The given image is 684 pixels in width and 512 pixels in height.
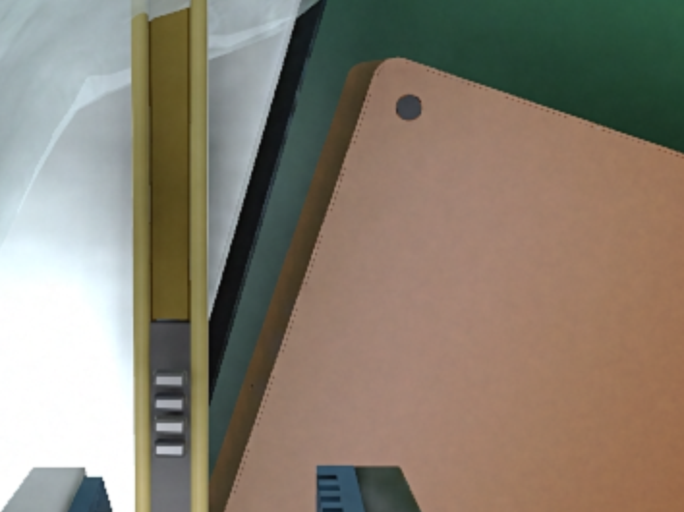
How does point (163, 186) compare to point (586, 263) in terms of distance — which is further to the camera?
point (586, 263)

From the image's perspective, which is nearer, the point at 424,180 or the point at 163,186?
the point at 163,186

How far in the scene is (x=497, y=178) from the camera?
0.707 meters

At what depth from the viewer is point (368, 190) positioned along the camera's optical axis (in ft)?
2.311

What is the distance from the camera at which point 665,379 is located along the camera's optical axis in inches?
28.49

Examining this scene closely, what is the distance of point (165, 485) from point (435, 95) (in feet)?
1.658

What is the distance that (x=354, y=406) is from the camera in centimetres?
71.7

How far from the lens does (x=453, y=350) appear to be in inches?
28.19

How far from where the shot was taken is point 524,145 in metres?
0.706

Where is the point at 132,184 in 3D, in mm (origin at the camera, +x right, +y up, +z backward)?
(-29, 10, -207)

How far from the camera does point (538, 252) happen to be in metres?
0.713

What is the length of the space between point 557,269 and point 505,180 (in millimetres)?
50

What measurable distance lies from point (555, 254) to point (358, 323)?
100 mm

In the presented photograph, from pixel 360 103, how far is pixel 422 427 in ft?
0.526

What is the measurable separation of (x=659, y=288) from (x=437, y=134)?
0.131 metres

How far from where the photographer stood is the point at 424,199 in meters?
0.707

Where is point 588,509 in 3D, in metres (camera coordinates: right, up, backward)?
(0.121, -0.125, -0.729)

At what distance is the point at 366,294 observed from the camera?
71.0cm

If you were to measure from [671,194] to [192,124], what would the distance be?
537 millimetres

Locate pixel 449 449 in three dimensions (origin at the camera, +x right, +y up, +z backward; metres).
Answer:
(0.052, -0.094, -0.722)

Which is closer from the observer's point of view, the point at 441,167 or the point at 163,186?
the point at 163,186
